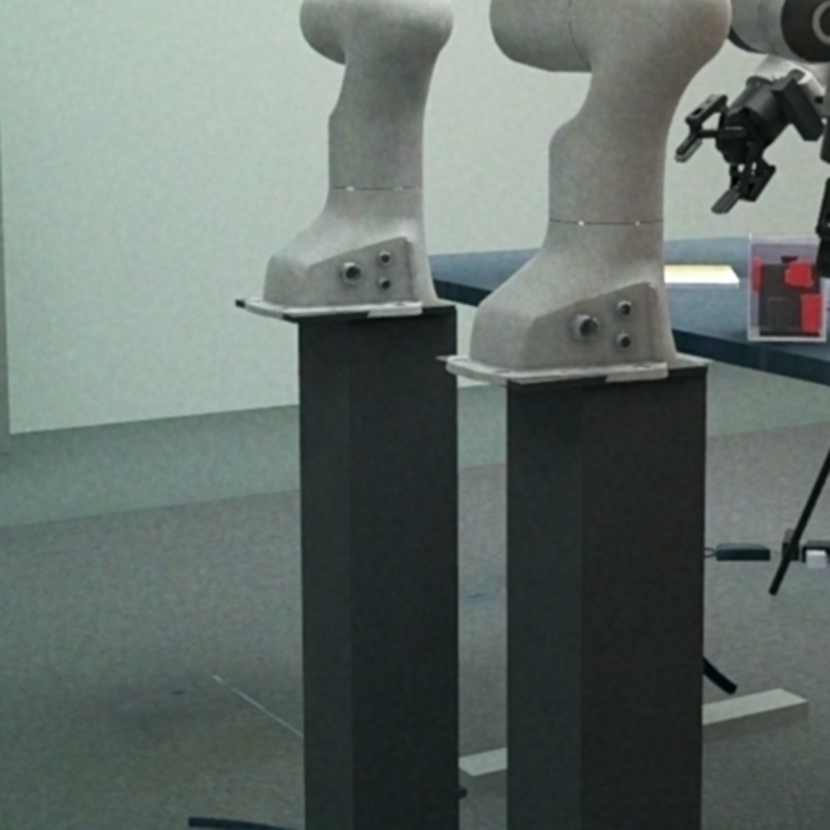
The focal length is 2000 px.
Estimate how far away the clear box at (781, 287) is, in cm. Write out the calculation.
Real size ≈ 8.1 cm
Endpoints: (748, 287), (827, 287)
Size in the image = 827 − 748 = 79 px
Distance = focal length × real size / size in the image = 2000 × 8.1 / 79 = 205.1 cm
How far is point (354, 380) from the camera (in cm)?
226.8
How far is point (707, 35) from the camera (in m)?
1.797
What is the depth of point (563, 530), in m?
1.878
